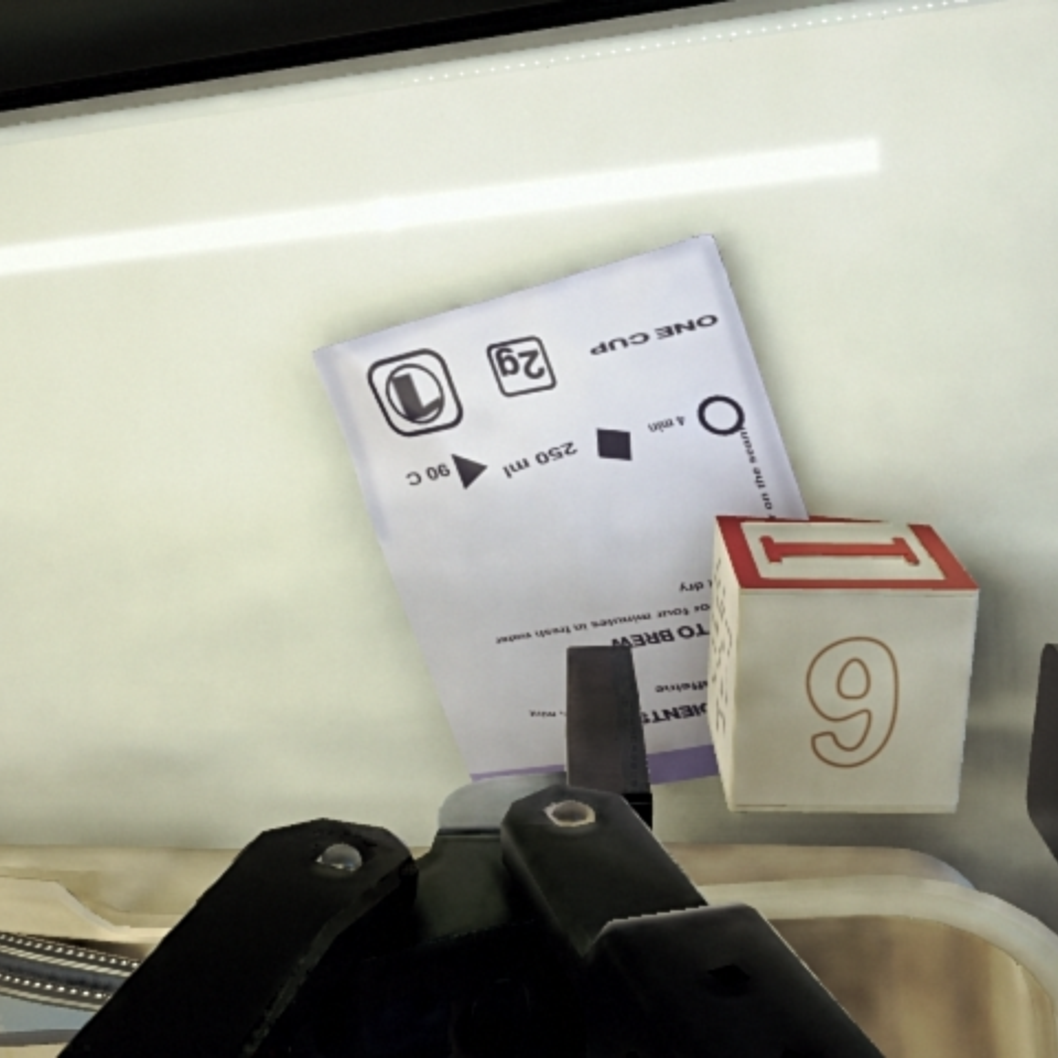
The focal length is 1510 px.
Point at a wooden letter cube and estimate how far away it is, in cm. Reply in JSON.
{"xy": [867, 602], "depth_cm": 18.0}
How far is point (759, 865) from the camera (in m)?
0.22
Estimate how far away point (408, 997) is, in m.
0.12
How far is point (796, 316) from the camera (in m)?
0.20
